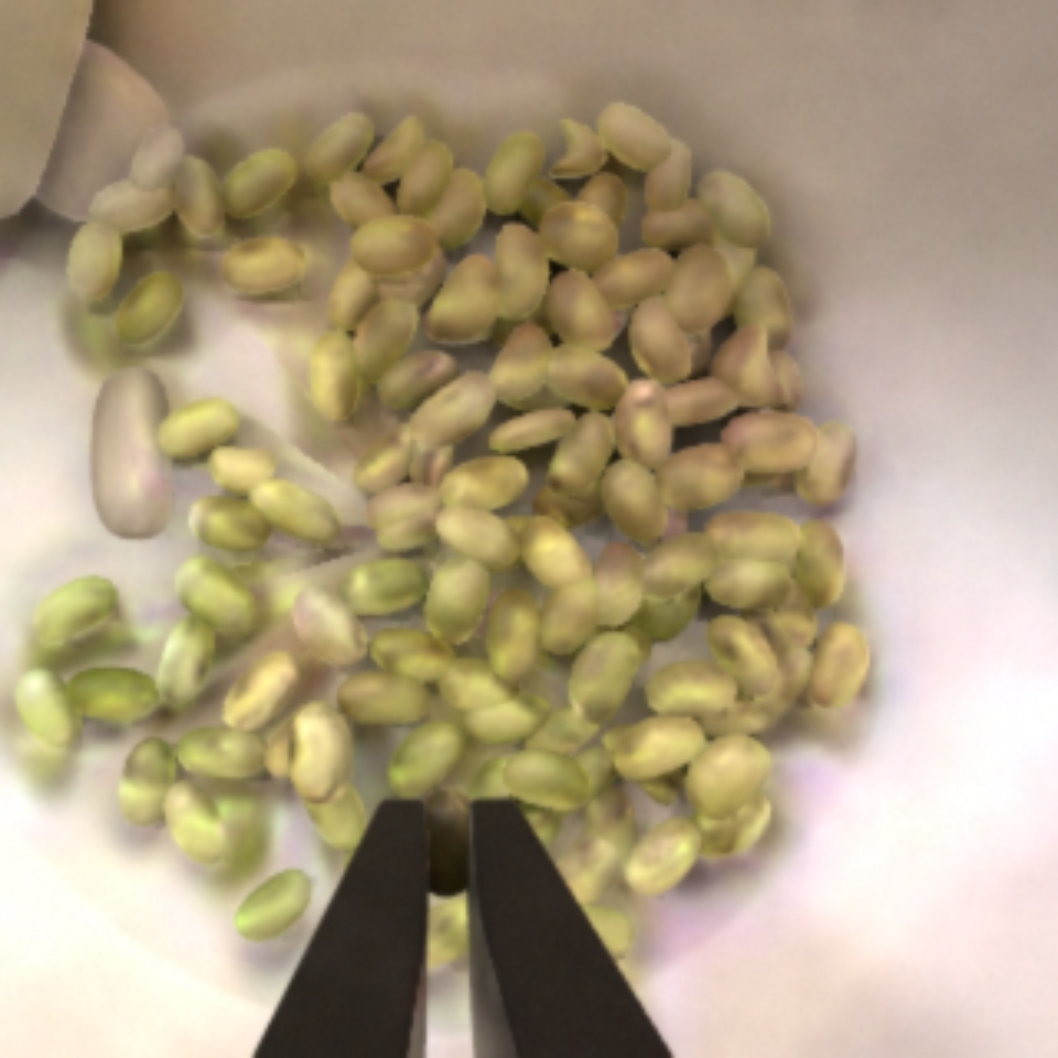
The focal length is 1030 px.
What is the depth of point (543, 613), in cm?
13.5
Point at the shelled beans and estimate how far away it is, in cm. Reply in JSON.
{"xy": [514, 312], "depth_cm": 13.8}
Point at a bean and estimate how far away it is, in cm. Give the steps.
Pixel: (81, 613)
Endpoints: (33, 627), (115, 586)
Size in the image = sqrt((115 - 33)^2 + (627 - 586)^2) = 92 px
Real size ≈ 1.2 cm
Depth = focal length * real size / size in the image = 1030 * 1.2 / 92 = 13.4 cm
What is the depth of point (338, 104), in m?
0.146
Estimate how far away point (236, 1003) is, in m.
0.135
